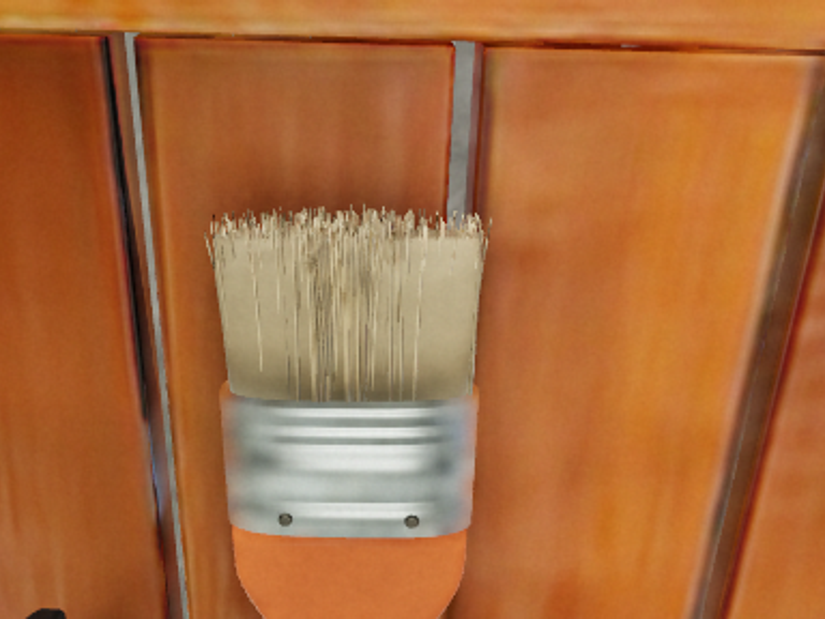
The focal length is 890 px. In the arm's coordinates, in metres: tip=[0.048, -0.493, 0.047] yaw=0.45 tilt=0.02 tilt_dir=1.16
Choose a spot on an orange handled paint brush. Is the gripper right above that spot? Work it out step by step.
Orange handled paint brush: pixel (321, 461)
Going straight down, the gripper lands at: (352, 527)
Error right in the picture ≈ -0.005 m
Error up in the picture ≈ 0.011 m
Picture right, in the arm's axes = (cos(yaw), sin(yaw)) = (cos(0.45), sin(0.45)) = (0.900, 0.435)
Picture up, in the arm's axes = (-sin(yaw), cos(yaw)) = (-0.435, 0.900)
Move = error right × picture right + error up × picture up = -0.005 × (0.900, 0.435) + 0.011 × (-0.435, 0.900) = (-0.009, 0.008) m
New position = tip + move = (0.048, -0.493) + (-0.009, 0.008) = (0.039, -0.485) m
Distance to move = √((-0.009)² + 0.008²) = 0.012 m
Lined up (within 0.02 m)? 0.012 < 0.02, so yes
